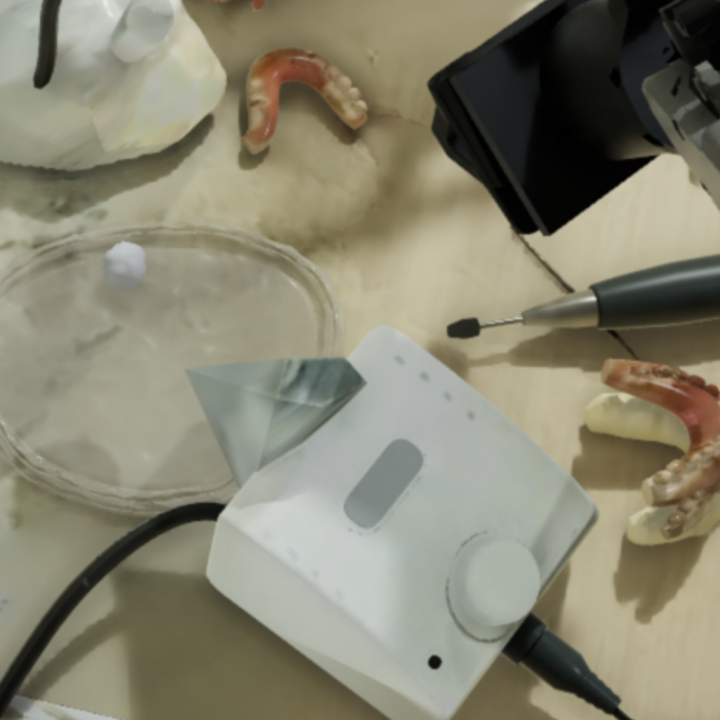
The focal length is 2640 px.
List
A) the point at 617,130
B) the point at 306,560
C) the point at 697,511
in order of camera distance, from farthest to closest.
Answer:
the point at 697,511, the point at 306,560, the point at 617,130

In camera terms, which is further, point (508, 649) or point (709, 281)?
point (709, 281)

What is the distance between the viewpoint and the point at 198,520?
3.332 ft

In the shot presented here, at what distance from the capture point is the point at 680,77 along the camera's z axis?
0.813 m

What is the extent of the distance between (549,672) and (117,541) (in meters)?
0.172

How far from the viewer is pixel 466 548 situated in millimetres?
980

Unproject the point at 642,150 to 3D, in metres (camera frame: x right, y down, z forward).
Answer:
(0.096, -0.071, 0.898)

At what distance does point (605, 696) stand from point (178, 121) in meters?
0.294

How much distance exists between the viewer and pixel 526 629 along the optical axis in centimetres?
100.9

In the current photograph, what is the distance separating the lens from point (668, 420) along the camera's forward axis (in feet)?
3.499

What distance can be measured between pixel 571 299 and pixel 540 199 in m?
0.162

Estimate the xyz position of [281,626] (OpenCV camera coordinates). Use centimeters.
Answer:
(-3.0, 10.3, 101.6)

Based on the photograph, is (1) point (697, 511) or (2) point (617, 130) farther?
(1) point (697, 511)

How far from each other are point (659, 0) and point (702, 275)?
0.237m

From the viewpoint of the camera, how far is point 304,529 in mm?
964

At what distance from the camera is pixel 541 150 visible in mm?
923

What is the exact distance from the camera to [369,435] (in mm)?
980
